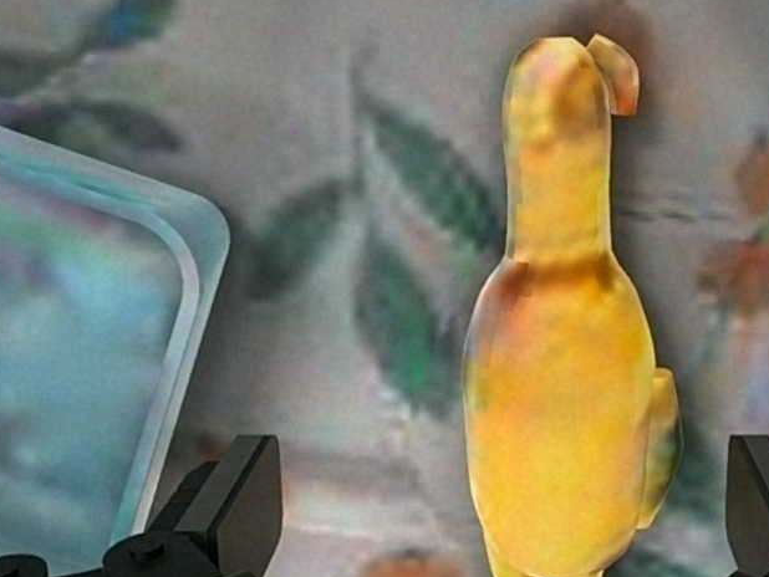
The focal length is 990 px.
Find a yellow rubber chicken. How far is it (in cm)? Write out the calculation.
Location: (581, 401)
Edges: (465, 341), (648, 327)
Apparent size = sqrt((648 - 465)^2 + (341 - 327)^2) = 184 px
True size ≈ 3.9 cm
Distance from the camera = focal length * true size / apparent size = 990 * 3.9 / 184 = 21.0 cm
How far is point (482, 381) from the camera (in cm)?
20.3
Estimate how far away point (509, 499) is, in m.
0.204
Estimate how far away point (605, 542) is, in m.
0.206
